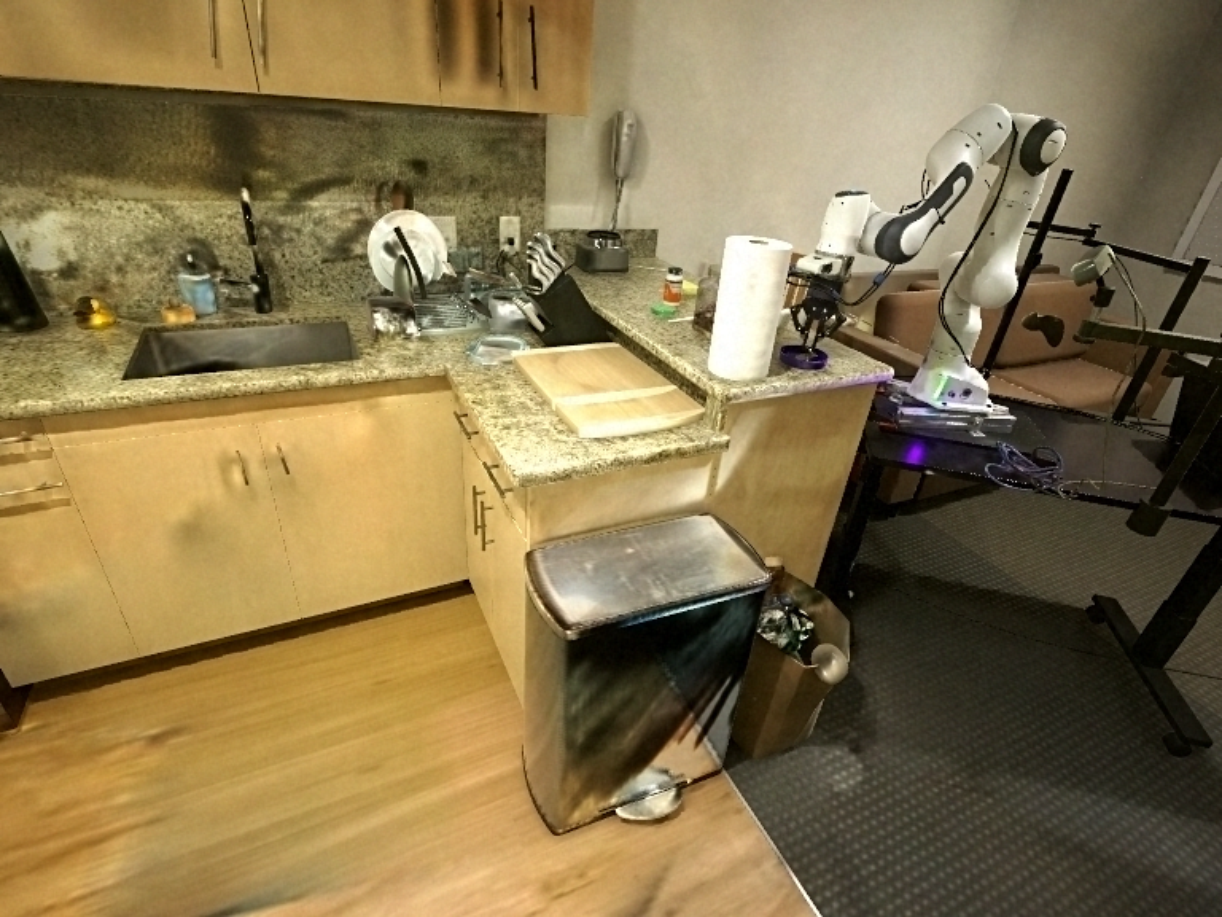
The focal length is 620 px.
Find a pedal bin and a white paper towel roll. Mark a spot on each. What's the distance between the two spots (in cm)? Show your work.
Pedal bin: pixel (657, 667), depth: about 128.3 cm
White paper towel roll: pixel (745, 303), depth: about 128.2 cm
Offset in the image plane: about 77.0 cm
Depth offset = 128.3 - 128.2 = 0.1 cm
Distance = sqrt(offset in the image plane^2 + depth offset^2) = sqrt(77.0^2 + 0.1^2) = 77.0 cm
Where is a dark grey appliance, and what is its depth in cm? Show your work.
Position in the image: (607, 260)
Edge pixels: (575, 253), (629, 253)
Apparent size = 629 - 575 = 54 px
True size: about 18.2 cm
Depth = focal length * true size / apparent size = 620 * 18.2 / 54 = 209.0 cm
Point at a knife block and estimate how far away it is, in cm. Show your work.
Position in the image: (562, 317)
Edge pixels: (538, 335), (589, 304)
Apparent size = sqrt((589 - 538)^2 + (335 - 304)^2) = 60 px
True size: about 16.5 cm
Depth = focal length * true size / apparent size = 620 * 16.5 / 60 = 170.5 cm
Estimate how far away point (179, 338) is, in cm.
173.7
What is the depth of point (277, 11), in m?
1.373
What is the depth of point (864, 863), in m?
1.440
